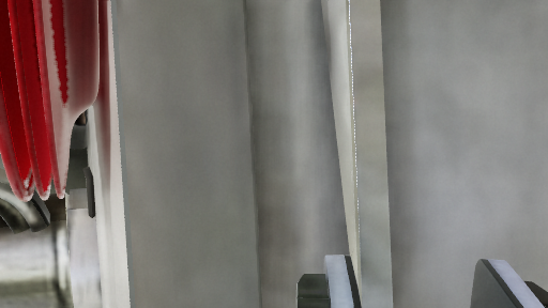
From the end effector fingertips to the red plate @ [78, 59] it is 6 inches.
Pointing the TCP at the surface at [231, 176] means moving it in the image up.
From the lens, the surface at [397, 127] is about 9 inches away.
